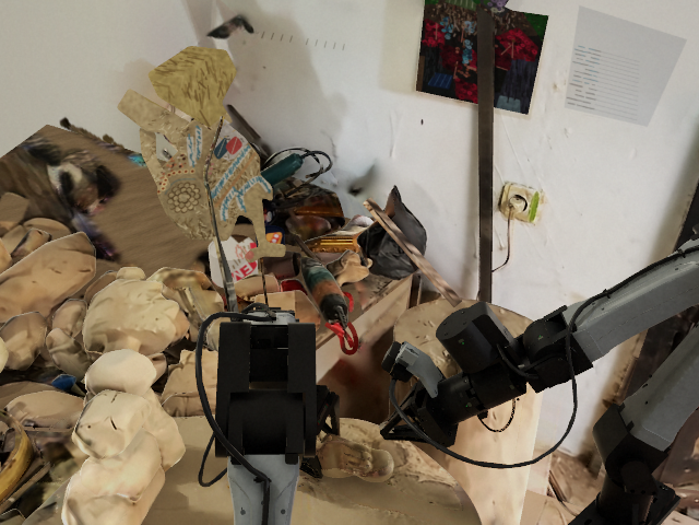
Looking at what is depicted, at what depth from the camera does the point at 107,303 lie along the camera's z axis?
136.0 cm

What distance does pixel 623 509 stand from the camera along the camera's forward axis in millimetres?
951

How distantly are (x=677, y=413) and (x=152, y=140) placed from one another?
80.7cm

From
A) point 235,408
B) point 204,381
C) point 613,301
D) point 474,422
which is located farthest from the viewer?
point 474,422

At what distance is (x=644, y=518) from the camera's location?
0.964 m

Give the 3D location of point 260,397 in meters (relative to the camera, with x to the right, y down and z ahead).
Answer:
(-0.081, 0.122, 0.657)

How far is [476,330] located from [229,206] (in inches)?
17.20

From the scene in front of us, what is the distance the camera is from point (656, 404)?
890 mm

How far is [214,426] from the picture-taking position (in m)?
0.596

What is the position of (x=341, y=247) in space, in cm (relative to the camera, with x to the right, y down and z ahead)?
(-1.9, -3.4, 169.2)

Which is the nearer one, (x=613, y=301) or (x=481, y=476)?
(x=613, y=301)

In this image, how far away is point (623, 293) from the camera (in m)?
0.852

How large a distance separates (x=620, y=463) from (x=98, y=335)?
913 millimetres

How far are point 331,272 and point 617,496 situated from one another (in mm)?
790

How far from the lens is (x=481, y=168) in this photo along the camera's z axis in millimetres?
1609

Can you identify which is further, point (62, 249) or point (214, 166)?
point (62, 249)

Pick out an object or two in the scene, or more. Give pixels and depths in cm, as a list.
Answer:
- wooden stick (384,222): 159.9 cm
- flat decorative puppet (217,190): 109.2 cm

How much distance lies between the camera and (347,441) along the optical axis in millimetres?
1041
